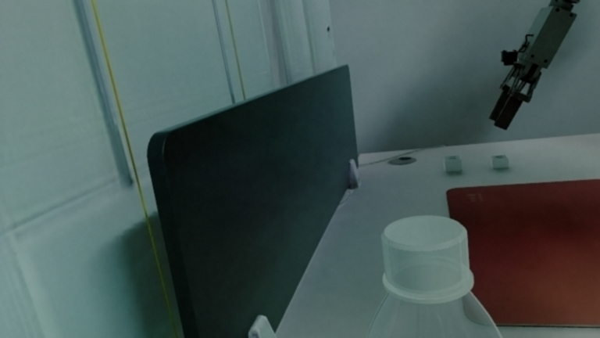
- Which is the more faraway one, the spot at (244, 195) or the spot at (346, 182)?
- The spot at (346, 182).
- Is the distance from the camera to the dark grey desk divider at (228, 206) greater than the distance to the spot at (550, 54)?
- No.
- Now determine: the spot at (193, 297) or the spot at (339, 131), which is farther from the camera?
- The spot at (339, 131).
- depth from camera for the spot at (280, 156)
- ~53.6 cm.
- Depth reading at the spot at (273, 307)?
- ~48.3 cm.
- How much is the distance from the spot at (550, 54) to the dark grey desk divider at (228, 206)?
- ~65.3 cm.
